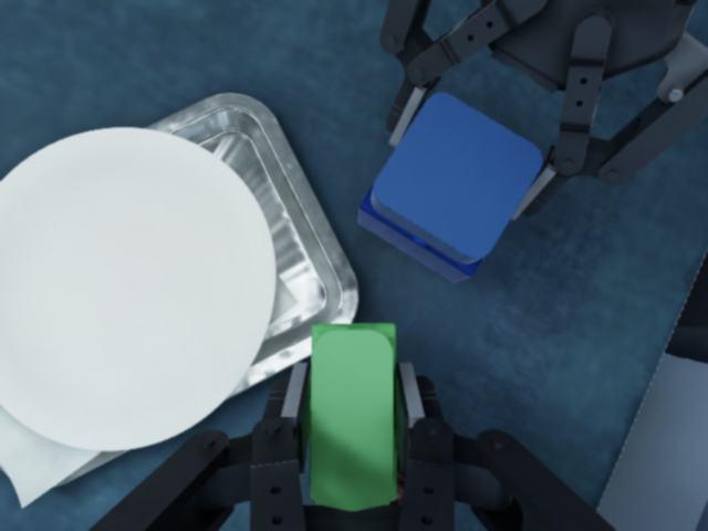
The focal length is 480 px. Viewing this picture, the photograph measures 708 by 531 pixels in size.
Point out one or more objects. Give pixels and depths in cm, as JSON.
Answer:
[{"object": "white plate", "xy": [162, 219], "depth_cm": 33.2}, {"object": "green toy block", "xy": [336, 458], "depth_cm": 15.9}, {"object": "blue toy block", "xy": [435, 185], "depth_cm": 21.4}]

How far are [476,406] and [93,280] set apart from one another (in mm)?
272

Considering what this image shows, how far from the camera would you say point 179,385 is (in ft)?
1.04

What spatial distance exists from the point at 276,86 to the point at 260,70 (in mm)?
17

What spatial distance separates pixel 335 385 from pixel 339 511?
48 millimetres

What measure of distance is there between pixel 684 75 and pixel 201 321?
0.951ft

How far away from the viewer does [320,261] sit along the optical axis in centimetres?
33.2

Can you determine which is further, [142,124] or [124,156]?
[142,124]

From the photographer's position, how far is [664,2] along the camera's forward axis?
0.556ft

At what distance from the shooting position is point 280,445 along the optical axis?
0.458 feet

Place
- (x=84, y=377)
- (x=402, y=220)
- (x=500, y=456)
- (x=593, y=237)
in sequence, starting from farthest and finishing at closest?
(x=593, y=237), (x=84, y=377), (x=402, y=220), (x=500, y=456)

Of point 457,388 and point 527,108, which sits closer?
point 457,388

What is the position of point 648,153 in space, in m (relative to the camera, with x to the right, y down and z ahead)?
(0.122, -0.047, 0.201)

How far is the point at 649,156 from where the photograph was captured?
202 millimetres

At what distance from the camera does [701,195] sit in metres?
0.35

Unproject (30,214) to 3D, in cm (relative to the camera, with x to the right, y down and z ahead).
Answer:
(-21.7, -3.5, 32.5)

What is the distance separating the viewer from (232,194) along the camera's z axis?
1.059 feet

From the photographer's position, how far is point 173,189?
0.33 metres
